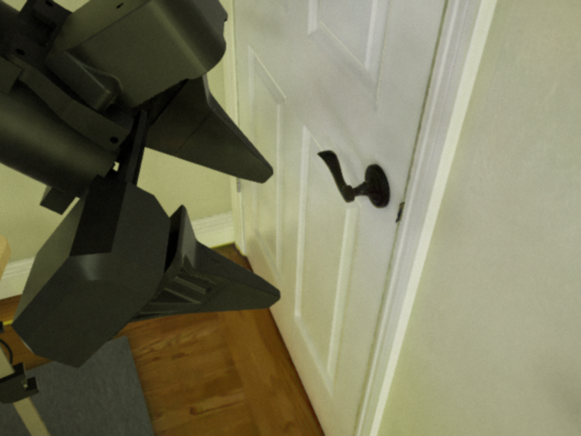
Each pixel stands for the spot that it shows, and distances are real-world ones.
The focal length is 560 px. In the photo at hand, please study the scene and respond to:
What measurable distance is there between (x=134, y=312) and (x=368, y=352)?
88.1 centimetres

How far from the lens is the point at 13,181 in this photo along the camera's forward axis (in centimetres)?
152.9

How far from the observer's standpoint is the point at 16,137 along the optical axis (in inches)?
8.32

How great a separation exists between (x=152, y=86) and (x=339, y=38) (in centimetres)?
67.4

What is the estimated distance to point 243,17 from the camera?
128.1 cm

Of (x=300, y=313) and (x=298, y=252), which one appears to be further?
(x=300, y=313)

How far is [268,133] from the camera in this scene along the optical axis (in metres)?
1.309

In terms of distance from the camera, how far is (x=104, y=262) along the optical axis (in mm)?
171

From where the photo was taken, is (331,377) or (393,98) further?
(331,377)

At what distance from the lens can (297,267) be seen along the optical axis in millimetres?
1341

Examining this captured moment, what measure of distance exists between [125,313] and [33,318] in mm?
31

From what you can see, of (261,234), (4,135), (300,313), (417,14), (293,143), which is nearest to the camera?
(4,135)

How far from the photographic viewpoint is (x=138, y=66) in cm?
19.9

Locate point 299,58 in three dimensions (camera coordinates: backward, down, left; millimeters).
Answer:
(-1006, -286, -16)

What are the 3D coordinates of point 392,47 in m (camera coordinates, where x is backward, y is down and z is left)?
(-0.691, -0.210, -0.126)

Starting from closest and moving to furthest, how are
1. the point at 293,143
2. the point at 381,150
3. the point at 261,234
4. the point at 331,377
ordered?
1. the point at 381,150
2. the point at 293,143
3. the point at 331,377
4. the point at 261,234

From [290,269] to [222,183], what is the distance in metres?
0.517

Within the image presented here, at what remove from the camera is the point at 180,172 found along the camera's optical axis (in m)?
1.710

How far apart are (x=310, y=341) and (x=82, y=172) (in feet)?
4.027

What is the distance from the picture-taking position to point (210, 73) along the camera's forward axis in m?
1.530

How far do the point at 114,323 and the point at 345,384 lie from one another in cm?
106.5

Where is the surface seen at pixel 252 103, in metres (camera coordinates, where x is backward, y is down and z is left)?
(-1.399, -0.286, 0.094)

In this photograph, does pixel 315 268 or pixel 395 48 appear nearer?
pixel 395 48
